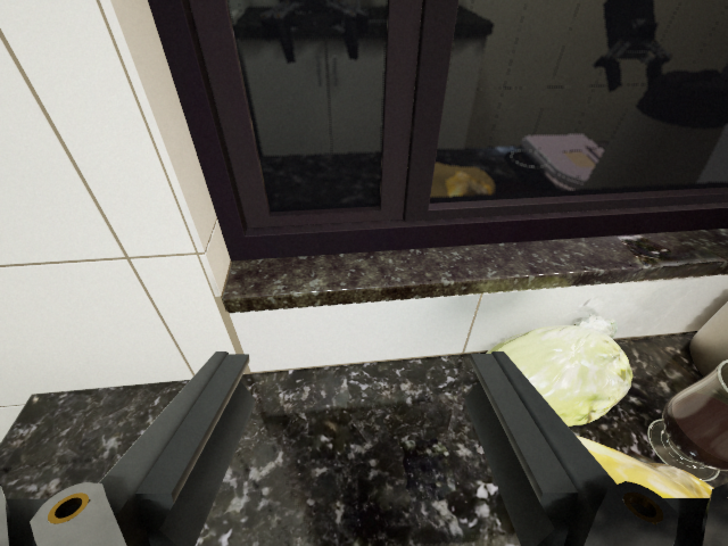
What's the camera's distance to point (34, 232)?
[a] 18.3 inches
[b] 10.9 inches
b
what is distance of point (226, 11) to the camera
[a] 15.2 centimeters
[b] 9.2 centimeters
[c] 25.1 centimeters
c
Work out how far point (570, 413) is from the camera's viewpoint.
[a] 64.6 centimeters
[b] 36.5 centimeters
b
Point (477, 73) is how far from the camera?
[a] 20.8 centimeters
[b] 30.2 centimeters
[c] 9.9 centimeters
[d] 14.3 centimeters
b
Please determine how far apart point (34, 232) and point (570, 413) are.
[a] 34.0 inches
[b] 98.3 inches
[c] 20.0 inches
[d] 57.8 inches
c
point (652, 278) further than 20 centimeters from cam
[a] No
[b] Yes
b
